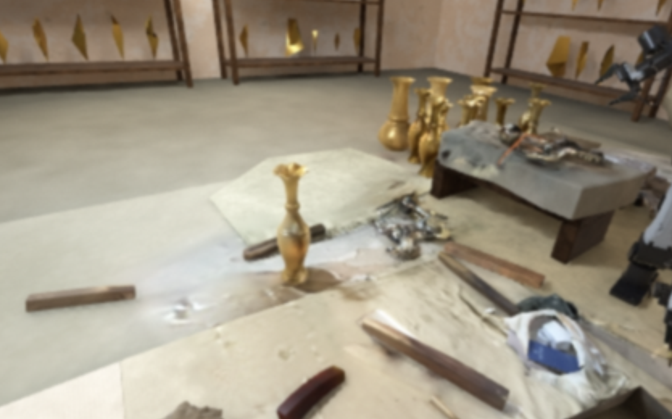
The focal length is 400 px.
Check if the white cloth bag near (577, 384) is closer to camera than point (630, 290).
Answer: yes
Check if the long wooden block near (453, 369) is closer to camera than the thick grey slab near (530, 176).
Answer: yes
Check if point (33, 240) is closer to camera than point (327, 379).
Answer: no
